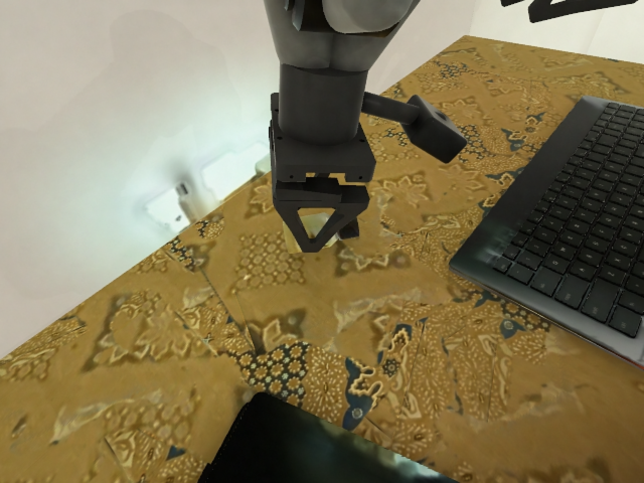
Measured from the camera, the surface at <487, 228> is thirty-three centimetres away.
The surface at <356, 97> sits twenty-two centimetres from the camera.
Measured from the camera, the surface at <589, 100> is forty-six centimetres away.
